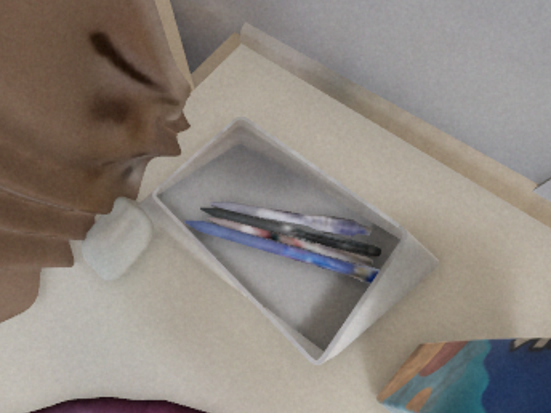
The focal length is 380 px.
How far away does the blue pen at (218, 231) sit from the point where this was shot? Round it. Say it as you would aloud. thirty-three centimetres
The spot at (116, 21) or the black pen at (330, 239), which one's closer? the spot at (116, 21)
If you measured straight from the blue pen at (218, 231) to the spot at (29, 92) with a ruler, what would you get? Round it. Say it as you would aloud. nineteen centimetres
If I'm looking through this camera, how far away is the spot at (100, 119)? Round it. Say it as you would aloud. twenty-four centimetres
Which is farther away in this picture, the spot at (95, 122) or the white plastic tray at (293, 303)? the white plastic tray at (293, 303)
I'd like the distance from the camera to the spot at (439, 356). Round it. Say it as you would aloud. twenty-six centimetres
Tell me if the spot at (77, 221) is beyond 61 centimetres from the camera. True or false? false
Which object, the spot at (29, 92) or the spot at (223, 207), has more distance to the camera? the spot at (223, 207)
